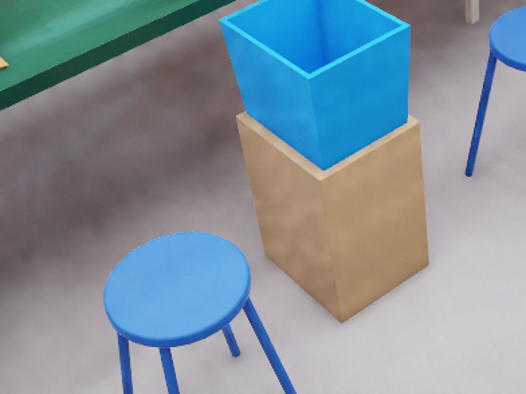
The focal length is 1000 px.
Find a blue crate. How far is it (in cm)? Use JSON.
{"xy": [324, 52], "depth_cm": 233.5}
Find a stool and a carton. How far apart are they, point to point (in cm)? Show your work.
Stool: at (148, 292), depth ~ 187.1 cm
Carton: at (371, 233), depth ~ 226.8 cm
Offset in the image plane ~ 43.6 cm
Depth offset = 226.8 - 187.1 = 39.7 cm
Total distance = sqrt(offset in the image plane**2 + depth offset**2) = sqrt(43.6**2 + 39.7**2) = 59.0 cm
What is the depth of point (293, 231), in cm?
232.7
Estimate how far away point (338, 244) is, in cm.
221.2
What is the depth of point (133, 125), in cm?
306.9
